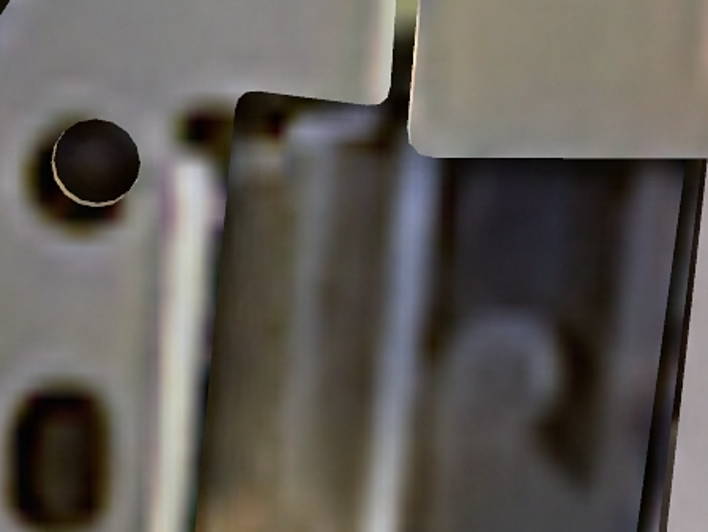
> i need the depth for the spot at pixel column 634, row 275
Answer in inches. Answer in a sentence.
The spot at pixel column 634, row 275 lies at roughly 3.1 inches from the camera.
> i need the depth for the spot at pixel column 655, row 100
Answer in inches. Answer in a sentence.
From the viewpoint of this photo, the spot at pixel column 655, row 100 is 2.7 inches away.
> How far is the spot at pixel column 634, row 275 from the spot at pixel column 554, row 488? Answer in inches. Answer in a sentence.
A string stretched from the spot at pixel column 634, row 275 to the spot at pixel column 554, row 488 would measure 0.4 inches.
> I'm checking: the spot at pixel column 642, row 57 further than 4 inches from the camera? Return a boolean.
False
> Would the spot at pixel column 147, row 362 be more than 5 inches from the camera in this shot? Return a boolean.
False
